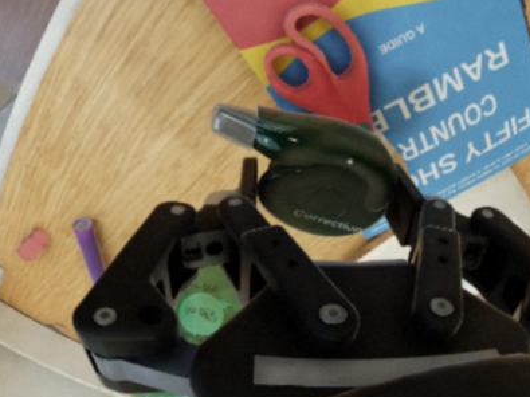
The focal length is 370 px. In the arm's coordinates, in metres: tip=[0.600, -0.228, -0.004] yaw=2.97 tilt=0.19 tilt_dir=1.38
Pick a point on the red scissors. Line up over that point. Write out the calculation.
Red scissors: pixel (321, 95)
Spot straight below the gripper: (310, 130)
Gap right in the image ≈ 0.002 m
Gap up in the image ≈ 0.025 m
Image right, in the arm's axes = (cos(yaw), sin(yaw)) = (cos(2.97), sin(2.97)) = (-0.985, 0.171)
Image up, in the arm's axes = (-sin(yaw), cos(yaw)) = (-0.171, -0.985)
Move = gap right × image right + gap up × image up = 0.002 × (-0.985, 0.171) + 0.025 × (-0.171, -0.985) = (-0.006, -0.024) m
Target = tip + move = (0.600, -0.228) + (-0.006, -0.024) = (0.594, -0.252) m
Length of the move = √((-0.006)² + (-0.024)²) = 0.025 m
Lined up before the move (within 0.02 m)? 0.025 ≥ 0.02, so no
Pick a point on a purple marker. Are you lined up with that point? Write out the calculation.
Purple marker: pixel (89, 246)
Spot straight below the gripper: (310, 130)
Gap right in the image ≈ -0.174 m
Gap up in the image ≈ -0.134 m
Image right, in the arm's axes = (cos(yaw), sin(yaw)) = (cos(2.97), sin(2.97)) = (-0.985, 0.171)
Image up, in the arm's axes = (-sin(yaw), cos(yaw)) = (-0.171, -0.985)
Move = gap right × image right + gap up × image up = -0.174 × (-0.985, 0.171) + (-0.134) × (-0.171, -0.985) = (0.194, 0.102) m
Target = tip + move = (0.600, -0.228) + (0.194, 0.102) = (0.794, -0.126) m
Length of the move = √(0.194² + 0.102²) = 0.219 m
Lined up (within 0.02 m)? 0.219 ≥ 0.02, so no
